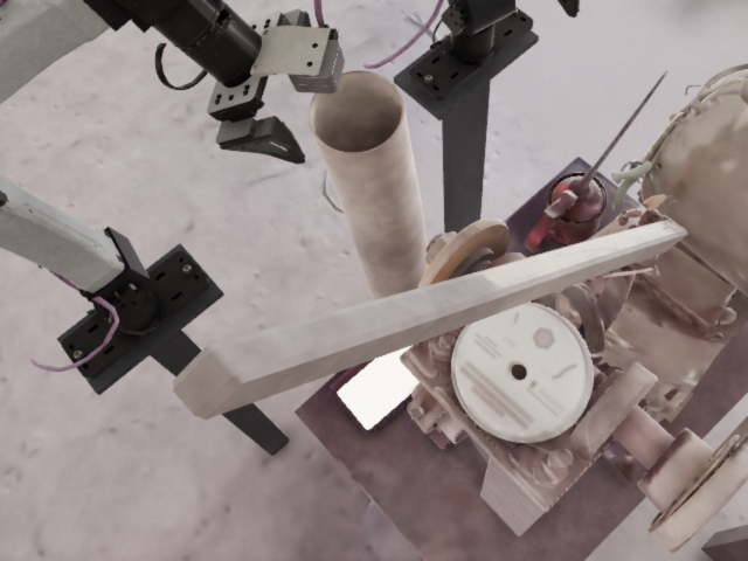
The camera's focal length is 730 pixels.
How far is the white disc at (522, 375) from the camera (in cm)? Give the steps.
Actual size ≈ 11.9 cm
Endpoints: (458, 400), (588, 351)
Apparent size = √((588 − 458)² + (400 − 351)²) = 139 px
Depth = focal length × actual size / apparent size = 730 × 11.9 / 139 = 62.5 cm
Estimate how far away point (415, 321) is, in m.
0.34
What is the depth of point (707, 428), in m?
0.88
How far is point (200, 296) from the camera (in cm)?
100.1
